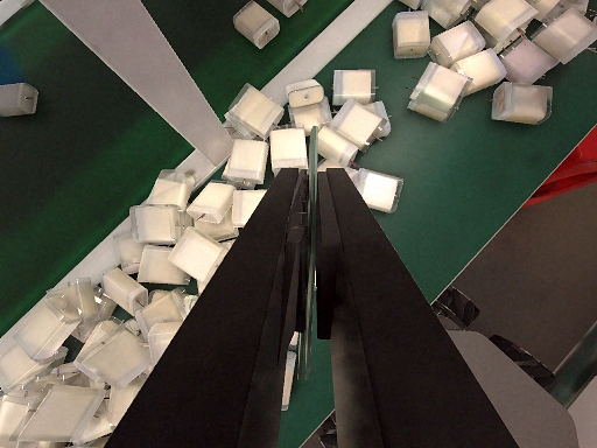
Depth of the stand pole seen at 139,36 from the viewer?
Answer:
~5.2in.
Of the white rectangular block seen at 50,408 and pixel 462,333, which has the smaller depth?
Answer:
The white rectangular block seen at 50,408.
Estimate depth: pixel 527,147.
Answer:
~10.2in.
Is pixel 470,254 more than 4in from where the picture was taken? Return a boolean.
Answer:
True
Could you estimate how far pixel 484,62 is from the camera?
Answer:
~10.2in.
